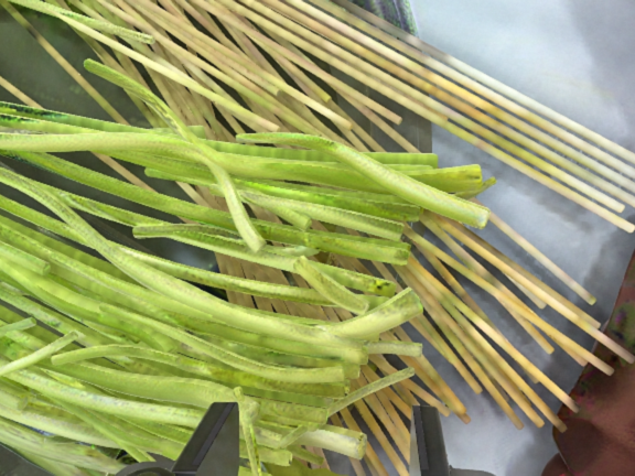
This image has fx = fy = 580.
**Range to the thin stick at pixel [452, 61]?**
Depth: 227mm.

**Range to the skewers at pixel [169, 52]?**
Depth: 273mm.

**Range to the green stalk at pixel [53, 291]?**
Depth: 215mm.

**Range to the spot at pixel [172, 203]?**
Depth: 226mm.

